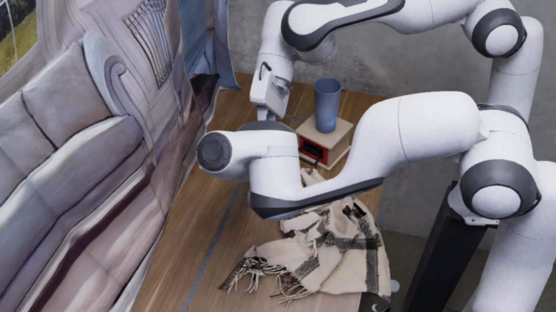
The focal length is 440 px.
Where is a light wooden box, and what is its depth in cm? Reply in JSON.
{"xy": [333, 139], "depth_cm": 149.5}
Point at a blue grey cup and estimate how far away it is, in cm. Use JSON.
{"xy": [331, 101], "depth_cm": 139.4}
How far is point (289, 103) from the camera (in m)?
1.781
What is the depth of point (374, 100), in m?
1.817
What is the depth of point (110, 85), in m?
1.032
